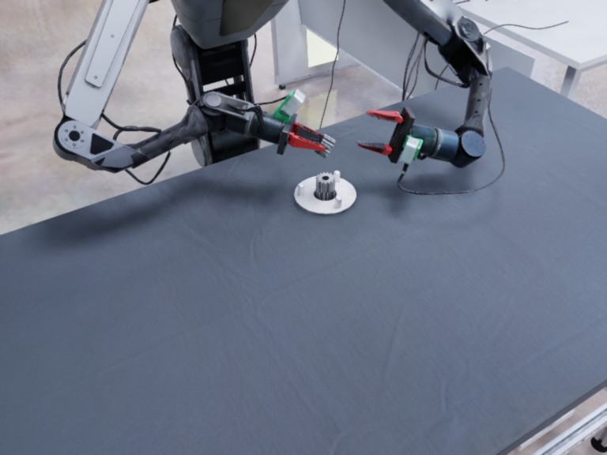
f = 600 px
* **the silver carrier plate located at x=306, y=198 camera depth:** 1.31 metres.
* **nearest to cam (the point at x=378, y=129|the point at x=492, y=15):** The point at x=378, y=129.
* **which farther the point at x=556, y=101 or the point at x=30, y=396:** The point at x=556, y=101.
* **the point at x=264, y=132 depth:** 1.20 metres.
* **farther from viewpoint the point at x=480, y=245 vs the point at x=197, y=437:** The point at x=480, y=245.
